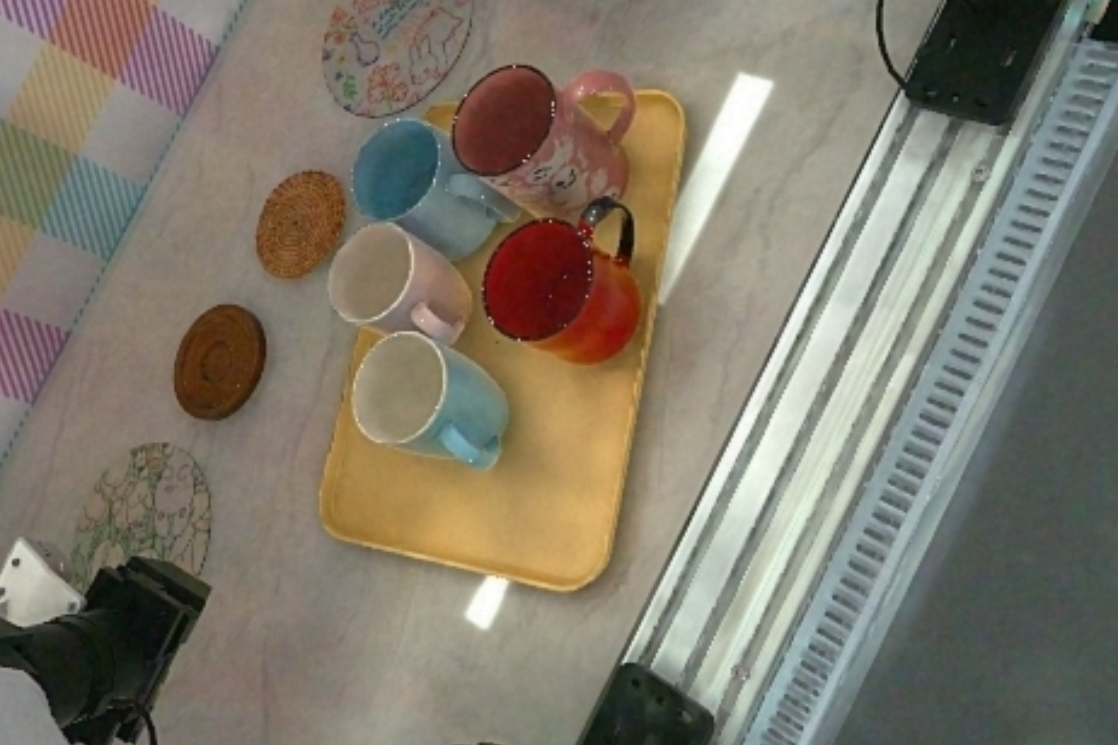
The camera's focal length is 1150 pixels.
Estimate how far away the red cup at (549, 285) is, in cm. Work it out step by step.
Real size ~ 11.0 cm
Edge pixels: (481, 292), (633, 277)
Apparent size = sqrt((633 - 481)**2 + (292 - 277)**2) = 153 px
Distance = focal length * real size / apparent size = 1150 * 11.0 / 153 = 82.7 cm
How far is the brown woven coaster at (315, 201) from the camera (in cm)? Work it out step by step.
Real size ~ 10.7 cm
Edge pixels: (279, 278), (321, 172)
Apparent size = sqrt((321 - 279)**2 + (278 - 172)**2) = 114 px
Distance = focal length * real size / apparent size = 1150 * 10.7 / 114 = 107.9 cm
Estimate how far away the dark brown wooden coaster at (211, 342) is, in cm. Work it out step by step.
Real size ~ 11.0 cm
Edge pixels: (200, 419), (239, 305)
Apparent size = sqrt((239 - 200)**2 + (419 - 305)**2) = 120 px
Distance = focal length * real size / apparent size = 1150 * 11.0 / 120 = 105.4 cm
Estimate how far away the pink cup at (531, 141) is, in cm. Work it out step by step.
Real size ~ 13.9 cm
Edge pixels: (450, 133), (626, 152)
Apparent size = sqrt((626 - 450)**2 + (152 - 133)**2) = 177 px
Distance = focal length * real size / apparent size = 1150 * 13.9 / 177 = 90.3 cm
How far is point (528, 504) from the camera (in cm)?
83.8
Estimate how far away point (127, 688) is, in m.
0.667
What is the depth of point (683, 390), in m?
0.808
